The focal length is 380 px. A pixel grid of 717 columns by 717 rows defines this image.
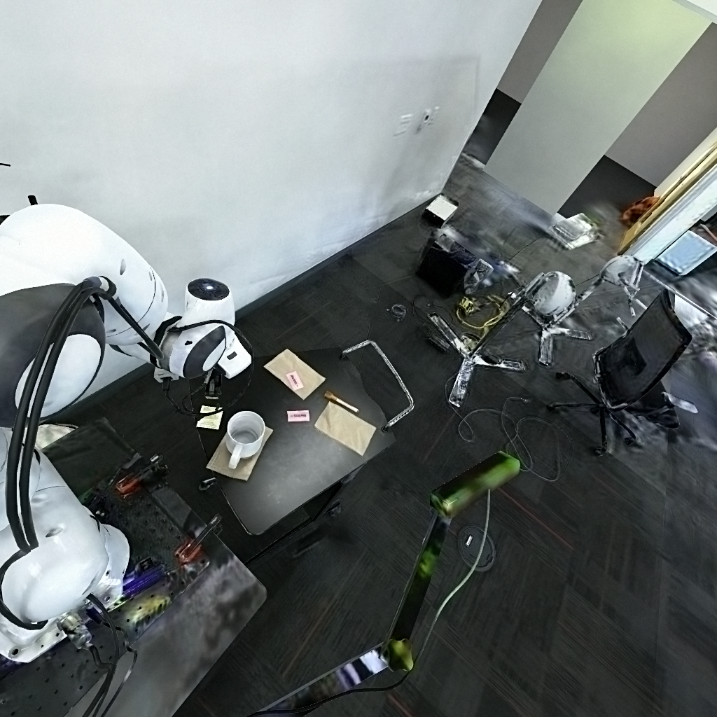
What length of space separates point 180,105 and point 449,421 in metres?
2.159

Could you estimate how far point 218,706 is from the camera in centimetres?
139.8

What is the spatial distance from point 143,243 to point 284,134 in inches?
31.15

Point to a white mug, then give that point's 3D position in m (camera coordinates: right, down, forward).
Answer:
(246, 437), at (-0.292, 0.208, 0.984)

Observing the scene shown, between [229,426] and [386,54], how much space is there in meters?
2.035

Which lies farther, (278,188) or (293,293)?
(293,293)

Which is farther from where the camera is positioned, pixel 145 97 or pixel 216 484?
pixel 216 484

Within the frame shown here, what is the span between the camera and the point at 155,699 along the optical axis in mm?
682

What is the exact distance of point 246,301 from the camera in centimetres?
240.1

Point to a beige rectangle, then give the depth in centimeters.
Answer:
(337,424), 111.4 centimeters

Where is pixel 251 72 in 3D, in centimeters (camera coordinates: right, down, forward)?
(-38.7, -103.7, 136.3)

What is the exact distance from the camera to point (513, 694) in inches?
67.67

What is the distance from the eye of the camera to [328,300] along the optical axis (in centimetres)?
283.8

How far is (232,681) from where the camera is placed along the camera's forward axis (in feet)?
4.755

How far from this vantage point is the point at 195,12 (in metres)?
1.090

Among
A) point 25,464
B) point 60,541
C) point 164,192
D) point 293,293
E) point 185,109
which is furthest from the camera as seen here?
point 293,293

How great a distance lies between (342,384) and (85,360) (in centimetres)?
94.6

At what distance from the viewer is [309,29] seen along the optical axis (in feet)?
4.721

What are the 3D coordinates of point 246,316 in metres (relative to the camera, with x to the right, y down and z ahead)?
(-0.748, -0.277, 2.501)
